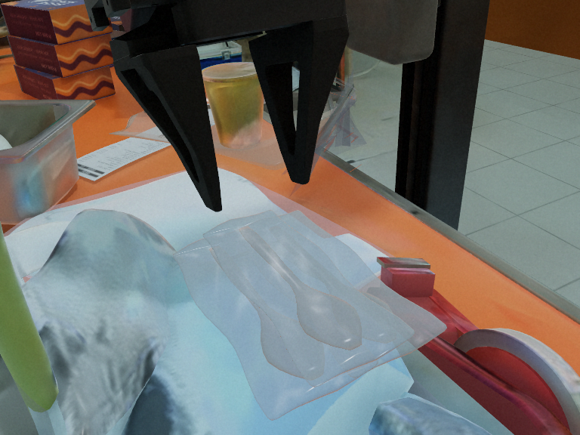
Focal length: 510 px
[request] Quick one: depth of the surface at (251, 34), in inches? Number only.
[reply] 9.8
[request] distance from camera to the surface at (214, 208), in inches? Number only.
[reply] 9.3
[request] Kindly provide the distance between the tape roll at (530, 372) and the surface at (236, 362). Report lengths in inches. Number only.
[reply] 5.4
